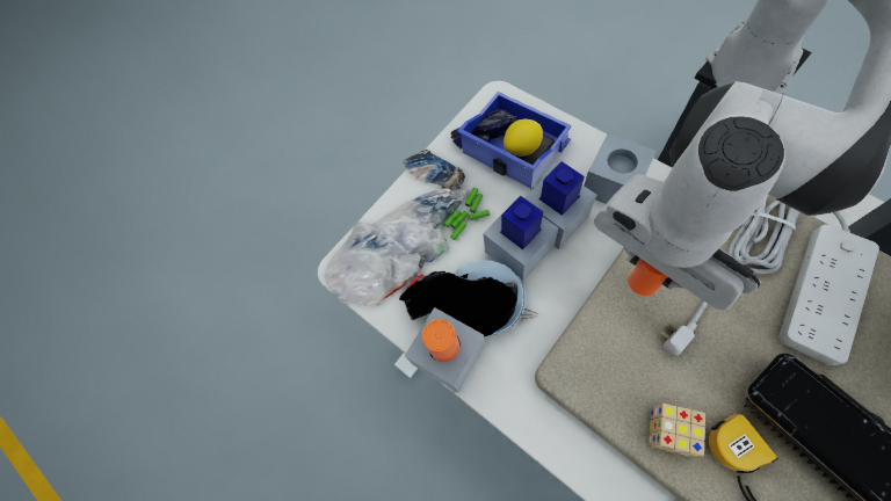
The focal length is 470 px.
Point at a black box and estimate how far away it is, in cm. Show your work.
Position in the image: (826, 422)
Edge pixels: (806, 457), (856, 401)
Size in the image = sqrt((856 - 806)^2 + (457 - 401)^2) = 75 px
Actual size ≈ 10.3 cm
Depth = focal length * actual size / size in the image = 470 * 10.3 / 75 = 64.5 cm
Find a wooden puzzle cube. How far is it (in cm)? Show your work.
Position in the image: (682, 423)
Edge pixels: (675, 452), (679, 407)
Size in the image = sqrt((679 - 675)^2 + (452 - 407)^2) = 45 px
Actual size ≈ 5.9 cm
Depth = focal length * actual size / size in the image = 470 * 5.9 / 45 = 61.6 cm
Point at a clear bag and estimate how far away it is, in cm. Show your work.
Position in the image: (370, 275)
Edge pixels: (352, 302), (392, 237)
Size in the image = sqrt((392 - 352)^2 + (302 - 237)^2) = 76 px
Actual size ≈ 14.4 cm
Depth = focal length * actual size / size in the image = 470 * 14.4 / 76 = 89.1 cm
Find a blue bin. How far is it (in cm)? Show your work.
Position in the image: (478, 145)
Edge pixels: (474, 117), (553, 158)
Size in the image = sqrt((553 - 474)^2 + (158 - 117)^2) = 89 px
Actual size ≈ 17.7 cm
Depth = focal length * actual size / size in the image = 470 * 17.7 / 89 = 93.5 cm
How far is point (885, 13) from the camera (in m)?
0.447
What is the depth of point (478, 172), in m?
0.957
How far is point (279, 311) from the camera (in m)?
1.658
